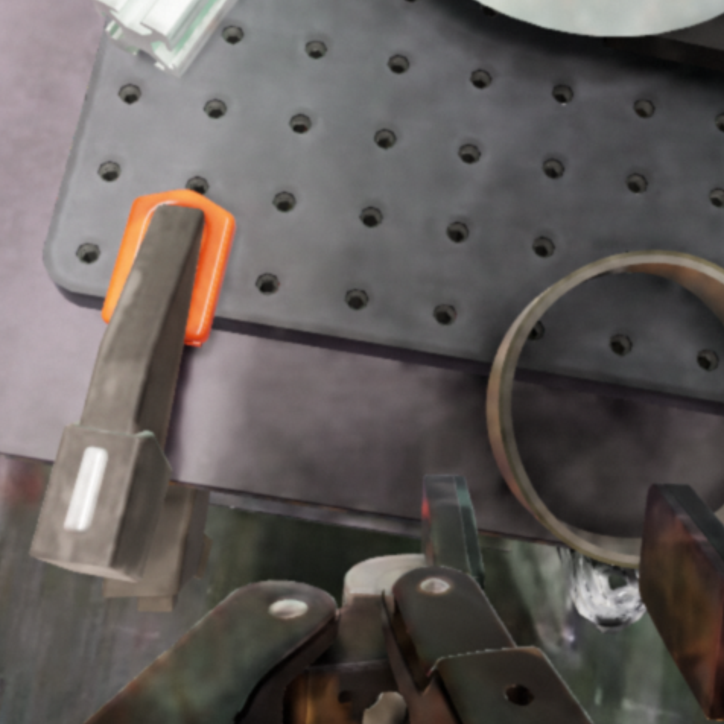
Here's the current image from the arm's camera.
From the lens, pixel (411, 528) is about 101.1 cm away.
The camera's distance to pixel (133, 560) comes out to 23.6 cm.
Between pixel (454, 260) and pixel (209, 400), the distance is 8.1 cm.
The real-world distance between pixel (461, 285) and pixel (306, 130) is approximately 6.8 cm.
The camera sees pixel (209, 400) at a depth of 27.9 cm.
